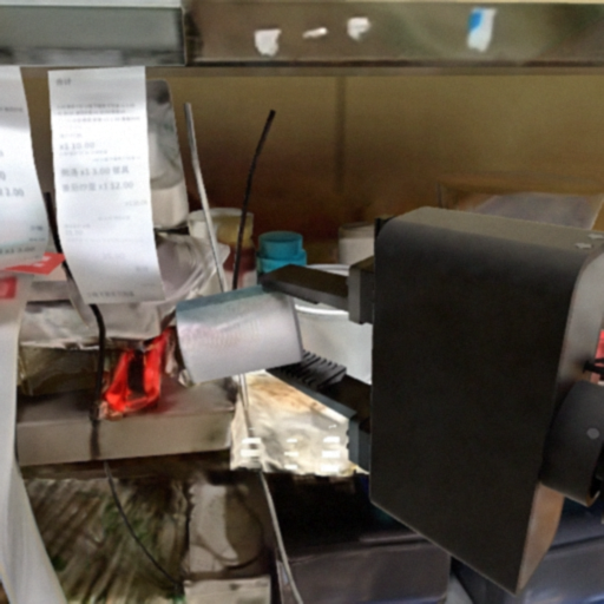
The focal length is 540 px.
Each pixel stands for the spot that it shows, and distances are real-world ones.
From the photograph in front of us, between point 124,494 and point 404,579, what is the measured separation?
339 millimetres

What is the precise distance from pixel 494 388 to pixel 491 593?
0.458m

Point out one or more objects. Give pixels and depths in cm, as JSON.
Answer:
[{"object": "white printed receipt", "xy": [115, 214], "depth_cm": 32.2}, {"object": "long thin grey strip", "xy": [223, 280], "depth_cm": 38.6}, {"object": "black cable", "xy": [102, 327], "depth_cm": 38.0}, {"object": "light grey cylinder", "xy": [238, 329], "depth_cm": 26.5}]

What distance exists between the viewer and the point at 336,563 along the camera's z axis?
0.530m

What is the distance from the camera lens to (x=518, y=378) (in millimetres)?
180

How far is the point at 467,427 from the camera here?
20.2cm

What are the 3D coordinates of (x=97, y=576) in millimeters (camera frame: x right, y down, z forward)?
(-215, 288, 564)

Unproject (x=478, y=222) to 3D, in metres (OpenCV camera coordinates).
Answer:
(0.065, -0.029, 0.197)

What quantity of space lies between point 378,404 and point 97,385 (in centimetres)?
24.1

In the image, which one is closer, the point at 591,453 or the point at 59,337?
the point at 591,453

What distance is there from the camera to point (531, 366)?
0.574ft

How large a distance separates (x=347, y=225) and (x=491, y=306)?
0.445 metres

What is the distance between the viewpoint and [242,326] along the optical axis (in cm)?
26.5

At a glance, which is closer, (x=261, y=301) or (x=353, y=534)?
(x=261, y=301)

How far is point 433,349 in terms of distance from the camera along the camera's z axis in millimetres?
201

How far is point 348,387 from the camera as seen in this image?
277mm

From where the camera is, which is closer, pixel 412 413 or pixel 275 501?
pixel 412 413

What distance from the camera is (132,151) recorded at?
321 mm
